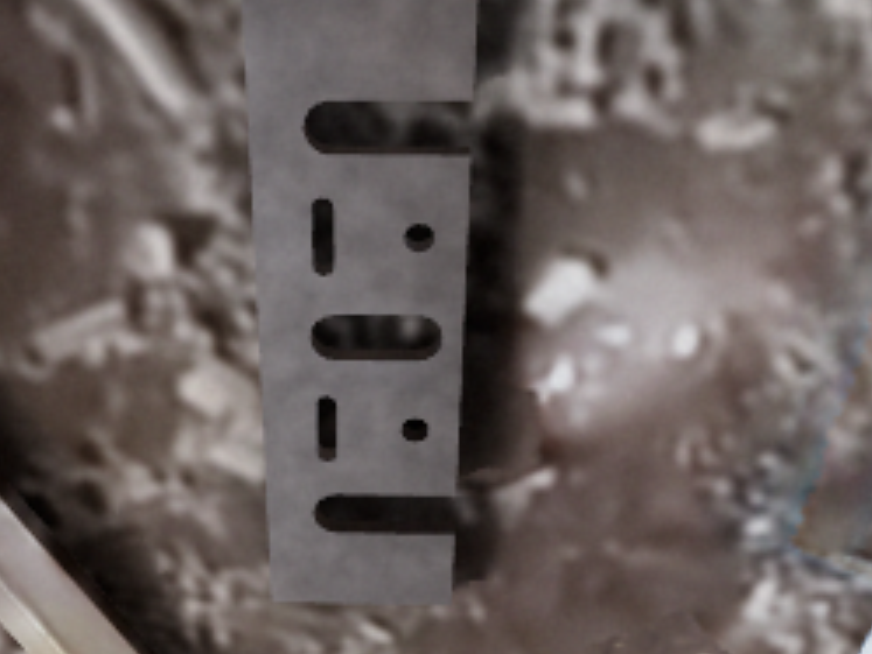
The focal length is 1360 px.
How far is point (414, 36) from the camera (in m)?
0.144
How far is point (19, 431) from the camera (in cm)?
17.7
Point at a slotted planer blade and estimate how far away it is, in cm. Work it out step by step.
Location: (390, 278)
Edge pixels: (255, 292), (464, 292)
Span in pixels = 464 − 255 = 209 px
True span ≈ 2.5 cm
Depth = focal length × true span / span in pixels = 1360 × 2.5 / 209 = 16.3 cm
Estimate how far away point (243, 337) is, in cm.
16.8
